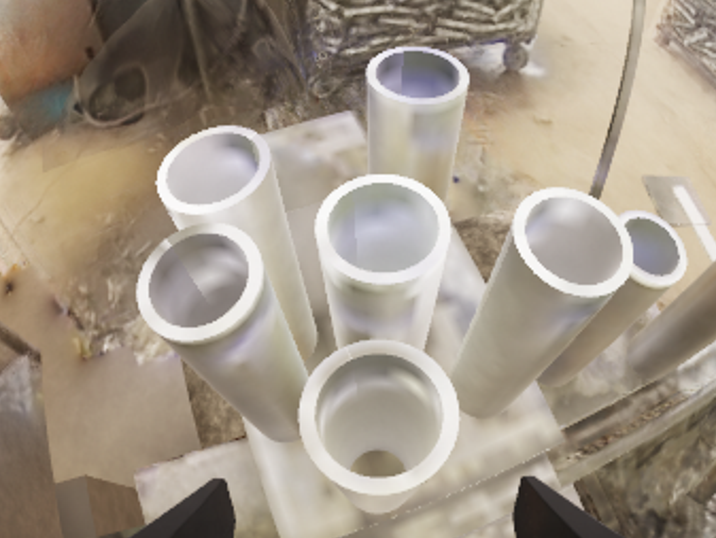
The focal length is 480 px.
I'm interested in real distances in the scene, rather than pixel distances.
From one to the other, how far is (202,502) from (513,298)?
0.410 feet

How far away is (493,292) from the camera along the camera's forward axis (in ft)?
0.594

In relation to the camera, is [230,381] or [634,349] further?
[634,349]

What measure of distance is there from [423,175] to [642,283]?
0.395 feet

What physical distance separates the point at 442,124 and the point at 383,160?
3.7 cm

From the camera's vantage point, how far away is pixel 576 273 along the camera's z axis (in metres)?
0.188

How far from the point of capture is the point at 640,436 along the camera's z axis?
0.342m

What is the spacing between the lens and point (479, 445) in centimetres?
27.5

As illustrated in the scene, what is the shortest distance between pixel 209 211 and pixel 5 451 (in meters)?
0.578

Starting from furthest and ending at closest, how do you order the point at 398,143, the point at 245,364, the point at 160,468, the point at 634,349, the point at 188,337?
the point at 634,349 > the point at 160,468 > the point at 398,143 > the point at 245,364 > the point at 188,337

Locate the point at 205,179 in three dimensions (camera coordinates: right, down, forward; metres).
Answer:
(-0.067, -0.040, 0.201)

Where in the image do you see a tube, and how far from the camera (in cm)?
(377, 383), 15.8 cm

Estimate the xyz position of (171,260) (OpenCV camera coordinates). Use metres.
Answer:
(-0.066, -0.004, 0.160)

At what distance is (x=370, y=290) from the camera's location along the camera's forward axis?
0.491ft

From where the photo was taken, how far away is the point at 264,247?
19.4 centimetres

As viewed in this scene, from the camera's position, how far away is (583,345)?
273mm

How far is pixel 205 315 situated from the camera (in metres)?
0.195

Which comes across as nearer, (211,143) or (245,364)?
(245,364)
